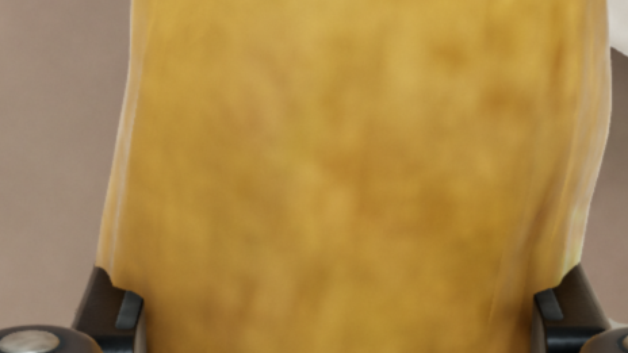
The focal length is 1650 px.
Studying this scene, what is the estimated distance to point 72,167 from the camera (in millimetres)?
320

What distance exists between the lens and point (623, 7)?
260mm

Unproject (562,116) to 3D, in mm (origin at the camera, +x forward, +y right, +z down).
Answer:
(141, 21, -5)

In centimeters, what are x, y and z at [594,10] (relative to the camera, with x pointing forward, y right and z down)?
(14.4, 2.5, -1.5)

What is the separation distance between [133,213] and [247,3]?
0.02 m

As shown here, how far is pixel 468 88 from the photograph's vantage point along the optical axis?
0.445 feet

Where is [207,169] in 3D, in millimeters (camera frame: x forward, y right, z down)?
(140, -9, -1)

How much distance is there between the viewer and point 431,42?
5.27 inches

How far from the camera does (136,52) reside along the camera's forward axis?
14.6 cm

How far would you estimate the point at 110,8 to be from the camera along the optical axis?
31.5 cm

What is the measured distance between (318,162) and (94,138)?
0.617ft

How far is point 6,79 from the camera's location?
31.7cm

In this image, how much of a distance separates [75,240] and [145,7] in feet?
0.60

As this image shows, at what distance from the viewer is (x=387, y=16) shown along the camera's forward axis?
0.438 ft

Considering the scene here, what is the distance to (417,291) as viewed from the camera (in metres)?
0.14
